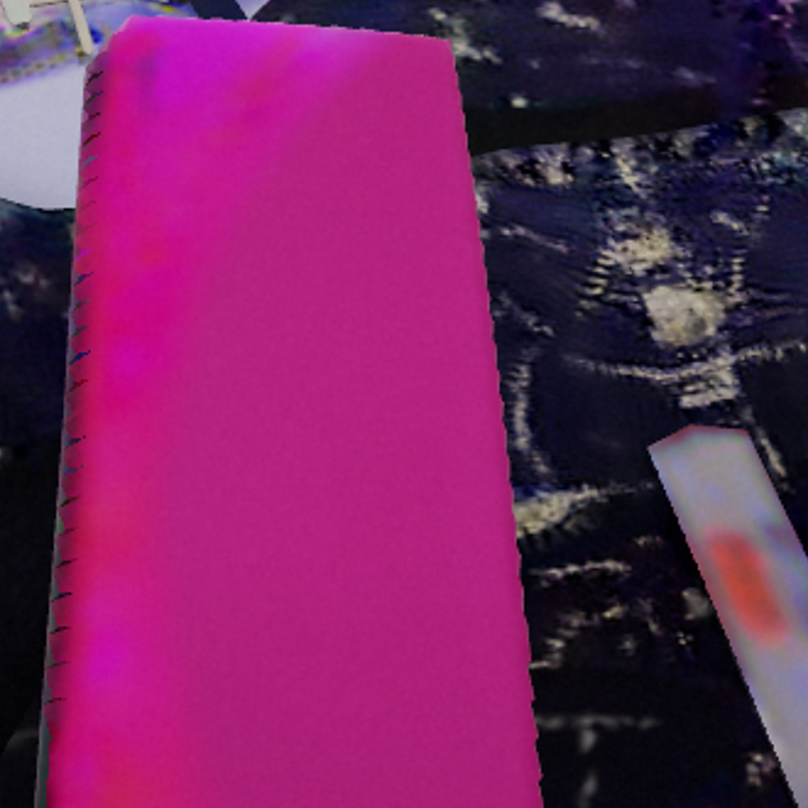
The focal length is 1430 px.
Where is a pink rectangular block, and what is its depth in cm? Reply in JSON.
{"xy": [199, 792], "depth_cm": 10.1}
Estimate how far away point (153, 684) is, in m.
0.107
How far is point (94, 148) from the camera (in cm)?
14.4
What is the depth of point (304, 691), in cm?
10.6
